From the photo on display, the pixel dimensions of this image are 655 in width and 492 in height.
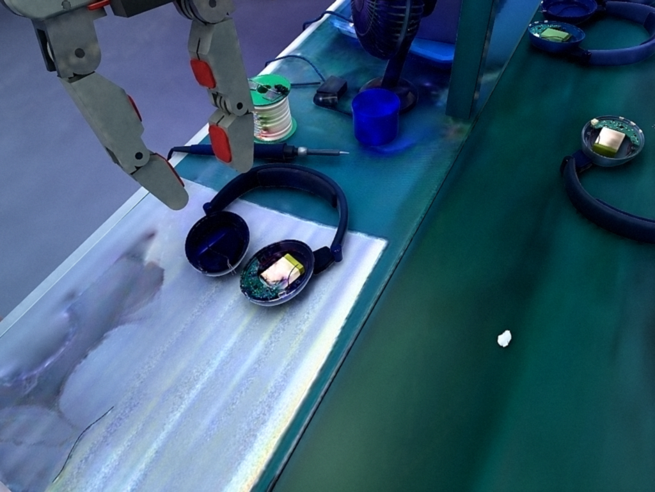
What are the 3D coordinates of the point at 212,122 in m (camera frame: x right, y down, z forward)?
(-0.100, -0.106, 0.414)

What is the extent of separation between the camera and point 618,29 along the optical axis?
74.8 centimetres

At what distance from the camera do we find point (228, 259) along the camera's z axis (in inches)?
19.70

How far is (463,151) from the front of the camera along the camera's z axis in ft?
1.97

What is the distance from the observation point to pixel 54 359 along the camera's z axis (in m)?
0.46

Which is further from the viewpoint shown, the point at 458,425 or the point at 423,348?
the point at 423,348

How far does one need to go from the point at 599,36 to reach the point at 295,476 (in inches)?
30.03

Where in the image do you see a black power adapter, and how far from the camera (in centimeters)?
(329,97), 66.9 centimeters

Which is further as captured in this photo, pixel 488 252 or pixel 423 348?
pixel 488 252

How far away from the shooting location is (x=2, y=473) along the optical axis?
0.40 meters

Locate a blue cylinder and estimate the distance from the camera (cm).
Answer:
[372,106], 59.3 cm

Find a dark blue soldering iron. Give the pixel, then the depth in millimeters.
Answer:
(270, 152), 601 millimeters

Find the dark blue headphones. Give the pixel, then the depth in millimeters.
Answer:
(222, 232), 530 millimeters

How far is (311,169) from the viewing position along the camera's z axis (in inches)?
21.81

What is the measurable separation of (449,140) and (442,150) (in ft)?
0.07

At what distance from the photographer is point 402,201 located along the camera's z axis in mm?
551

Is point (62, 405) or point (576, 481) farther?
point (62, 405)

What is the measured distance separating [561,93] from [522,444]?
489 mm

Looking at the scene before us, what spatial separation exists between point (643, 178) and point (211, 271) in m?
0.49

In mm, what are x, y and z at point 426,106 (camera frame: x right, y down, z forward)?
(136, -193, 660)

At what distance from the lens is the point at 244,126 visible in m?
0.41
